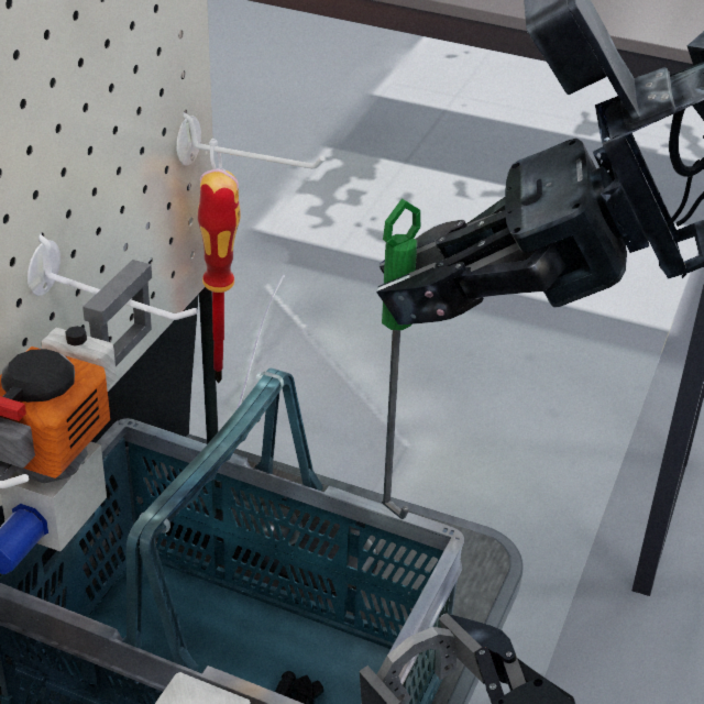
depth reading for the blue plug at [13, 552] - 71.5 cm
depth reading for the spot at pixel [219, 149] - 91.5 cm
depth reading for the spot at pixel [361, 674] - 75.0 cm
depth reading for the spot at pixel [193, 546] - 110.8 cm
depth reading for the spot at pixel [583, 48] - 65.1 cm
